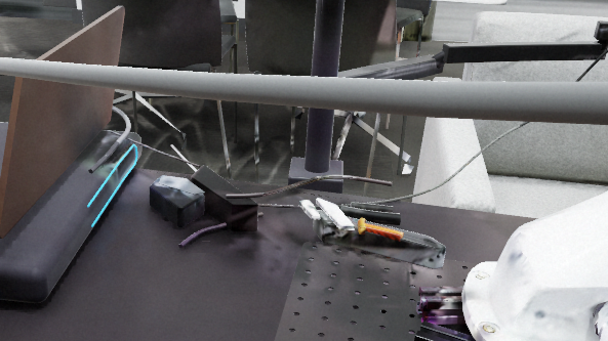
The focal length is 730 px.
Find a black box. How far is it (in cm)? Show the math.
Location: (228, 209)
Edge pixels: (213, 217), (235, 187)
Size in the image = sqrt((235 - 213)**2 + (217 - 187)**2) = 37 px
Real size ~ 4.3 cm
Depth = focal length * real size / size in the image = 730 * 4.3 / 37 = 84.8 cm
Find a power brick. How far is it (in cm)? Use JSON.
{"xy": [187, 198], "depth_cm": 83.6}
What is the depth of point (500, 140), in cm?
176.2
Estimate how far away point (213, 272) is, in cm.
74.4
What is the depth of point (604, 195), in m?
0.568
